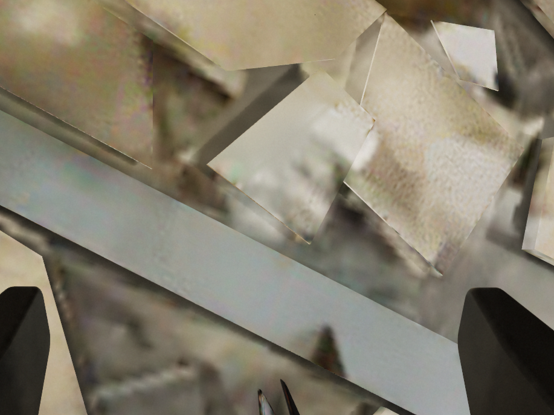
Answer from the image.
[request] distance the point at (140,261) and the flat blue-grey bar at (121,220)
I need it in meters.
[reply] Roughly 0.010 meters in a straight line.
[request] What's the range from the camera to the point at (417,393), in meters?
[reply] Somewhere near 0.199 meters.
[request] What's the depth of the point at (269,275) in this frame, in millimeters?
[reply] 184 millimeters, roughly.
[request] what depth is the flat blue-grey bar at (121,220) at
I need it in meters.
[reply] Somewhere near 0.170 meters.
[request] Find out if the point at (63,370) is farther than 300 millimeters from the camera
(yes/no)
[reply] No.
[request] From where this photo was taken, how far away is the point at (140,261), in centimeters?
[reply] I'd say 17.1 centimeters.
